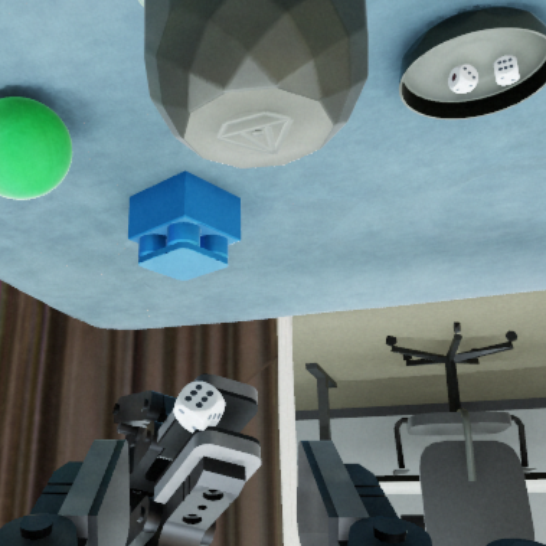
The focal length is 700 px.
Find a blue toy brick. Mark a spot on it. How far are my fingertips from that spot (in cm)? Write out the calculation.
Where the fingertips would meet: at (212, 493), depth ≈ 14.8 cm
Blue toy brick: at (193, 219), depth ≈ 51.7 cm
Ahead = object depth - fingertip depth = 51.7 - 14.8 = 36.9 cm
Right of the fingertips ≈ -0.1 cm
Down from the fingertips ≈ -9.5 cm
Total distance = √(ahead² + right² + down²) = √(36.9² + (-0.1)² + (-9.5)²) = 38.1 cm
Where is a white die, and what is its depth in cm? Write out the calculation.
Position in the image: (192, 406)
Edges: (181, 424), (217, 389)
Size in the image = √((217 - 181)² + (424 - 389)²) = 50 px
Physical size ≈ 1.6 cm
Distance from the camera = focal length · physical size / size in the image = 700 · 1.6 / 50 = 22.4 cm
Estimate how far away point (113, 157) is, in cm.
50.6
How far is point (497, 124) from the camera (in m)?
0.46
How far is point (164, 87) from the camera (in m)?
0.22
